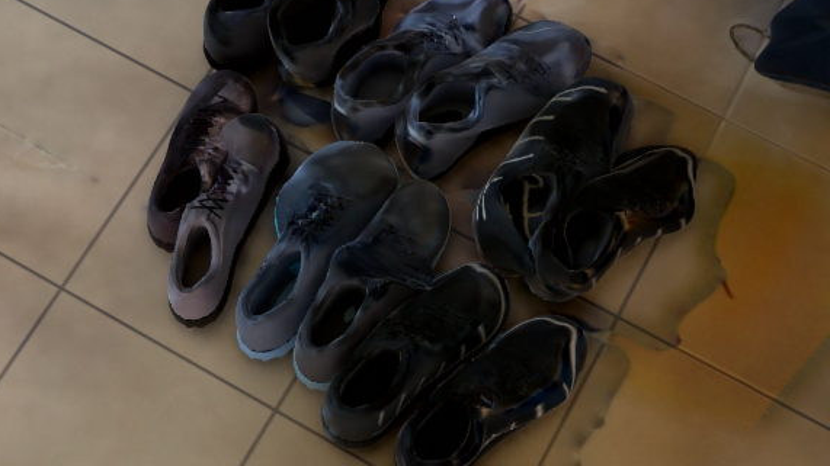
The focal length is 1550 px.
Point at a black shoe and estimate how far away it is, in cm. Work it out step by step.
Position in the image: (380, 385)
Endpoints: (324, 431), (501, 274)
Apparent span = √((501 − 324)² + (431 − 274)²) = 237 px
Actual span ≈ 27.2 cm
Depth = focal length × actual span ÷ apparent span = 1550 × 27.2 ÷ 237 = 177.9 cm
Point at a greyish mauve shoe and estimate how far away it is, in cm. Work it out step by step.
Position in the image: (255, 150)
Endpoints: (176, 320), (269, 117)
Apparent span = √((269 − 176)² + (320 − 117)²) = 223 px
Actual span ≈ 26.8 cm
Depth = focal length × actual span ÷ apparent span = 1550 × 26.8 ÷ 223 = 186.3 cm
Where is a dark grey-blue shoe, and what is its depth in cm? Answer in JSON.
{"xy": [413, 209], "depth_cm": 182.1}
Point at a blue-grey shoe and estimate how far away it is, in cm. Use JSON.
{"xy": [433, 150], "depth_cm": 183.7}
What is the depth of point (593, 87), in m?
1.86
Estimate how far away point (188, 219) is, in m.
1.78
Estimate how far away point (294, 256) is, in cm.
178.4
